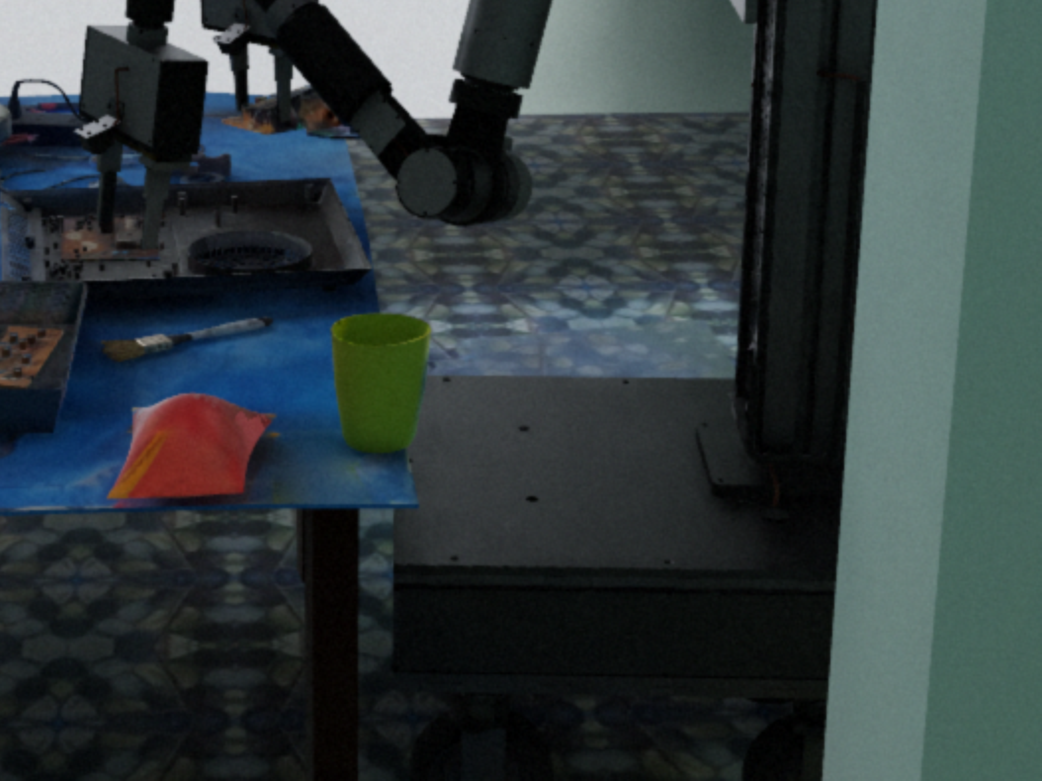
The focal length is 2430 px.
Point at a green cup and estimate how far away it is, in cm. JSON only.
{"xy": [362, 386], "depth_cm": 201.3}
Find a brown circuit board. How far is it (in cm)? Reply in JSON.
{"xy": [307, 101], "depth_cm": 266.2}
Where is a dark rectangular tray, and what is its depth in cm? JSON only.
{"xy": [291, 206], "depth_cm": 264.1}
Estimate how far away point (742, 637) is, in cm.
237.1
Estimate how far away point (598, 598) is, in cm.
236.6
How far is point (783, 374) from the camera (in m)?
2.481
